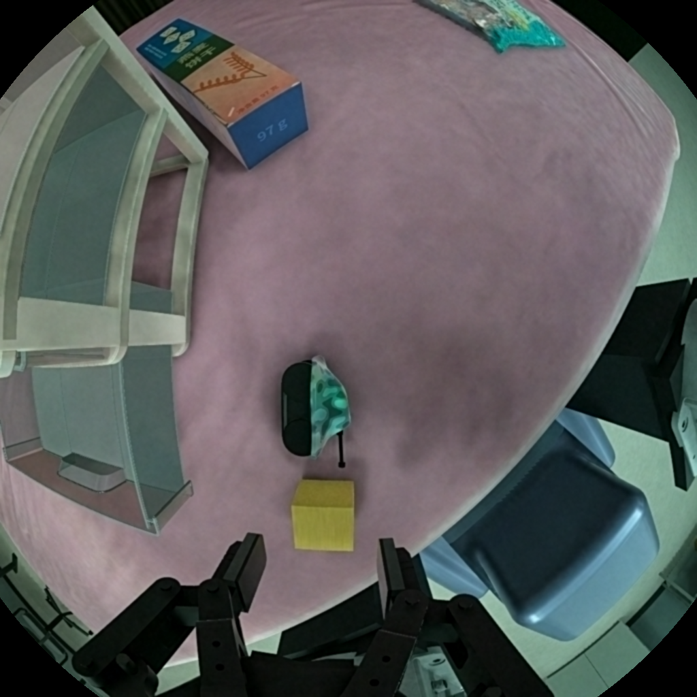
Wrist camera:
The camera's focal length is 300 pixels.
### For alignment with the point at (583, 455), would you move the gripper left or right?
right

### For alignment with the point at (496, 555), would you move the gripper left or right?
right

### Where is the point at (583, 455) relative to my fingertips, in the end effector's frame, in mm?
355 mm right; 63 mm down; 193 mm forward

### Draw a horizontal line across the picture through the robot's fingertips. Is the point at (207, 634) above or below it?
below

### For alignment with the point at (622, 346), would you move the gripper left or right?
right

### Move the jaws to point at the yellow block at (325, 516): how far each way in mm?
1 mm right; 6 mm up

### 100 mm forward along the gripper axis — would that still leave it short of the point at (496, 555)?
yep

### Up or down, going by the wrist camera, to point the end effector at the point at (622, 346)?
up

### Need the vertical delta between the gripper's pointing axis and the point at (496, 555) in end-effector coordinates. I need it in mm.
175 mm down

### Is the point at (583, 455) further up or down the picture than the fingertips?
up

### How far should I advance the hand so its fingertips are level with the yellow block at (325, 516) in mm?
26 mm

